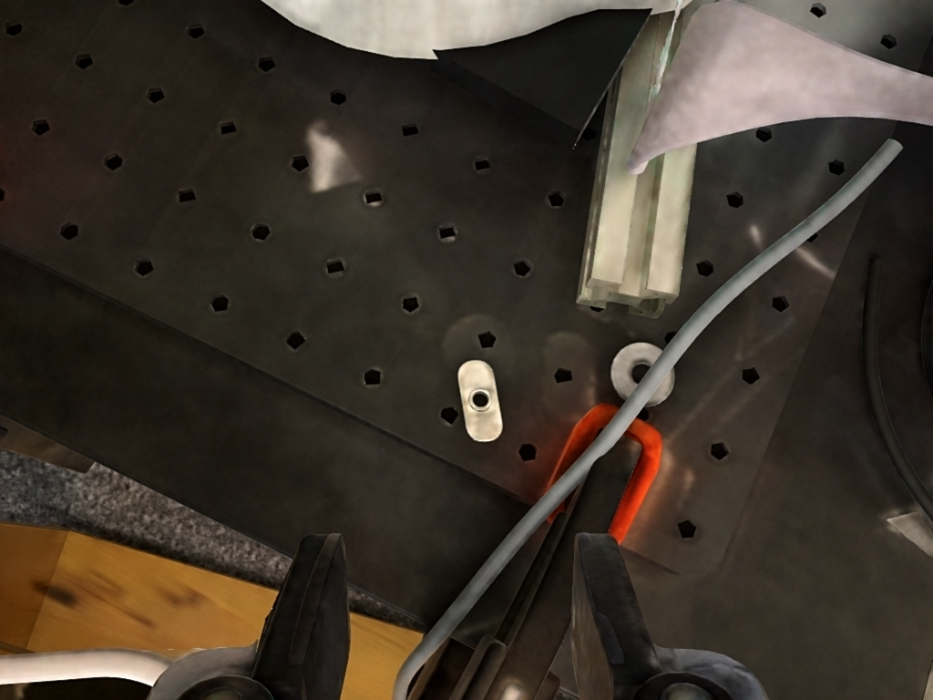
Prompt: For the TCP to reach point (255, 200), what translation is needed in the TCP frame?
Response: Left 6.4 centimeters / up 3.9 centimeters / forward 15.4 centimeters

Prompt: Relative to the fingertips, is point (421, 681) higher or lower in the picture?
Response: Lower

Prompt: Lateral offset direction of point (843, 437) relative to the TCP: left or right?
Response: Right

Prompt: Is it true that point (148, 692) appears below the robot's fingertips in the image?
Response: Yes

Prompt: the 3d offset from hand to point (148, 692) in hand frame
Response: Left 9.0 centimeters / down 9.2 centimeters / forward 9.4 centimeters

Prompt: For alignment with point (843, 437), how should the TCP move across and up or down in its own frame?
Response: Right 11.9 centimeters / down 3.2 centimeters

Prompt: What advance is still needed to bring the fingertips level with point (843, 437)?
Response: 13.8 centimeters

